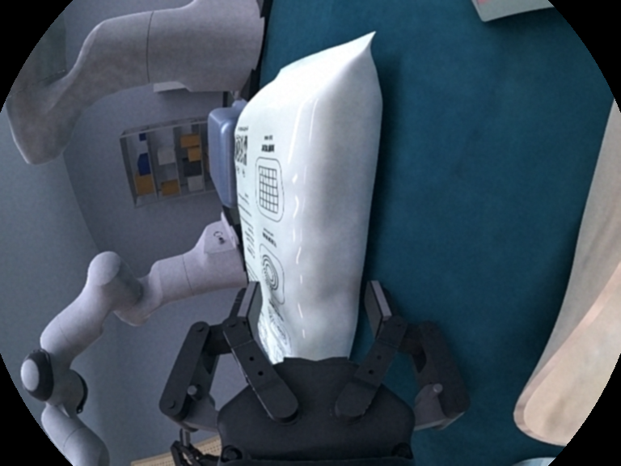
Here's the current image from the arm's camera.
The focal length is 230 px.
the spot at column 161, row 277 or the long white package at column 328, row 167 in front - the long white package at column 328, row 167
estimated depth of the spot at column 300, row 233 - 0.118 m
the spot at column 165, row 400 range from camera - 0.066 m
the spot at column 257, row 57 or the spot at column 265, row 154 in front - the spot at column 265, row 154
